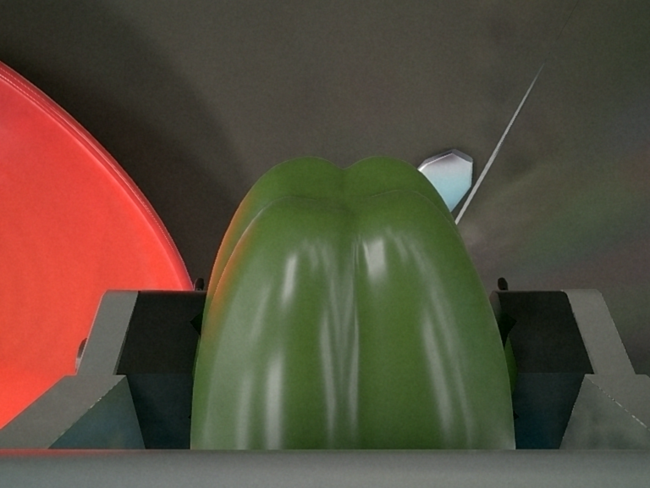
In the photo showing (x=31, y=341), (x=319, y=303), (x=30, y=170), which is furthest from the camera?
(x=31, y=341)

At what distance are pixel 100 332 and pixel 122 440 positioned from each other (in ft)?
0.046

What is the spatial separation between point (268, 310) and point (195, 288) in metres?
0.031

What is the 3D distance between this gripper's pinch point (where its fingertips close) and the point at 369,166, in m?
0.030

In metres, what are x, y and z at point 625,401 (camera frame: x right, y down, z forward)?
(0.036, 0.019, 0.087)

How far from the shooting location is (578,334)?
0.315 ft

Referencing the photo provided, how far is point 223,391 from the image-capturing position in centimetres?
8.1

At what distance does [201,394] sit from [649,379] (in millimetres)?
54

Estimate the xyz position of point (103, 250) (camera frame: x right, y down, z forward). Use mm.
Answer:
(-57, 2, 191)

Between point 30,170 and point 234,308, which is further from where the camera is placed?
point 30,170

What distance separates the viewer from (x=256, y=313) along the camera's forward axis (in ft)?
0.253

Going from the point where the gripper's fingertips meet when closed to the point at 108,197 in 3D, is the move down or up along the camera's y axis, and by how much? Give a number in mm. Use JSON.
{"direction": "up", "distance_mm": 22}

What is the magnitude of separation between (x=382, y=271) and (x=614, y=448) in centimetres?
3.9

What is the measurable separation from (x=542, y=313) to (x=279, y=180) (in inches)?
1.59

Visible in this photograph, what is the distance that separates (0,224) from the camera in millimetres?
187

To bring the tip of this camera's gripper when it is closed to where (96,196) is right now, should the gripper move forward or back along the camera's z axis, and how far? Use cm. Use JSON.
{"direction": "forward", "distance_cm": 6.9}

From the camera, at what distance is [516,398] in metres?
0.094

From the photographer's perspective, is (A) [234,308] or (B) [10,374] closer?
(A) [234,308]

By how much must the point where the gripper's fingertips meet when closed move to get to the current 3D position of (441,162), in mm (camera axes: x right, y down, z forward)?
(23, -30, 61)

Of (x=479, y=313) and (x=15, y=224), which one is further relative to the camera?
(x=15, y=224)

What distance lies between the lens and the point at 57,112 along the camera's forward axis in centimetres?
14.3

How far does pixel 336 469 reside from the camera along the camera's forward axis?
3.7 centimetres

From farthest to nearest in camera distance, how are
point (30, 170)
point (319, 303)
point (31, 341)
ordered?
1. point (31, 341)
2. point (30, 170)
3. point (319, 303)

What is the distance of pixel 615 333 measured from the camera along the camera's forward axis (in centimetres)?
9.6

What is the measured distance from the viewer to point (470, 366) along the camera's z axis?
0.263ft

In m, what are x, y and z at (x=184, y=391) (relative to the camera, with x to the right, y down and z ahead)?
(-0.018, 0.019, 0.093)
